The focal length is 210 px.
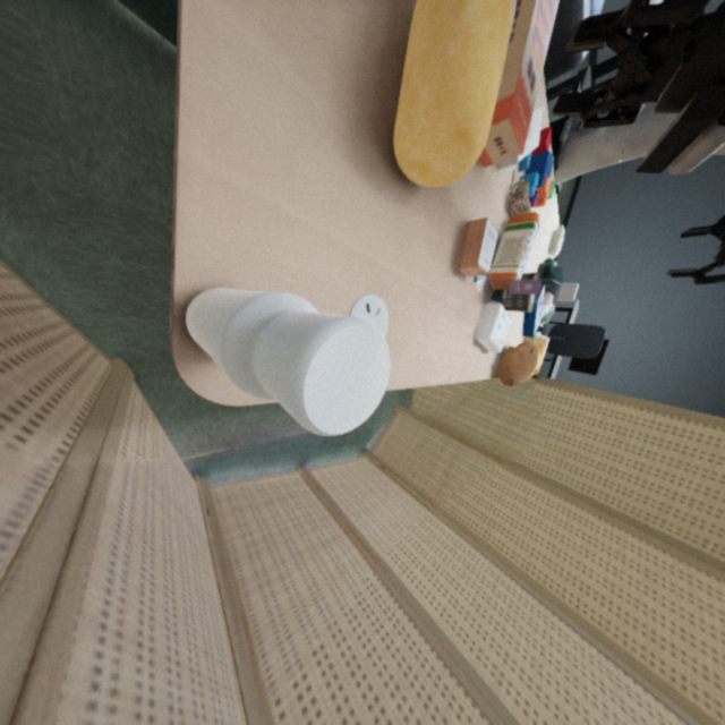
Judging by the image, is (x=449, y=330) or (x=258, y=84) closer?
(x=258, y=84)

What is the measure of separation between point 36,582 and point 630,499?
1.643m

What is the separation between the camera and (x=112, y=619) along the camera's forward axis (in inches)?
8.28

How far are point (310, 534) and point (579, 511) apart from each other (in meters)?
1.217

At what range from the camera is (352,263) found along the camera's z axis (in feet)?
0.779

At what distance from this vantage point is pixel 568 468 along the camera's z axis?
1.049 meters

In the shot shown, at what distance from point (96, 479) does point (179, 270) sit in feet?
1.103

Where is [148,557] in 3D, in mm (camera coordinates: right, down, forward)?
(-315, 288, 312)

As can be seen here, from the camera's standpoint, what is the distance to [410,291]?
322 millimetres

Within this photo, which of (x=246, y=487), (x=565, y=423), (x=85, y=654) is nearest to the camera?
(x=85, y=654)

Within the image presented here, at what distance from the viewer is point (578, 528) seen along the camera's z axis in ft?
3.085

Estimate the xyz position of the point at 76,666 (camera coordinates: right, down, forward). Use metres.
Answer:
(-0.220, 0.234, 0.163)

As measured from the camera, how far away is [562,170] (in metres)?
0.670

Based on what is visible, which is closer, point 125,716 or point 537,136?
point 125,716

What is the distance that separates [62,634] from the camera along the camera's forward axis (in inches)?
6.27

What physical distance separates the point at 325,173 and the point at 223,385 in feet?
0.689

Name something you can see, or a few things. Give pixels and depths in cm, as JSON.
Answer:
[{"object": "orange tea bottle", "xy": [504, 265], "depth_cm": 49.0}, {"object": "yellow plush keychain toy", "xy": [449, 126], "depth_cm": 18.0}, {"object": "white tissue pack", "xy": [495, 337], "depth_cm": 54.5}, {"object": "brown plush toy", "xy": [526, 364], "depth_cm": 70.4}]

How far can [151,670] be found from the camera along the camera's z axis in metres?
0.225
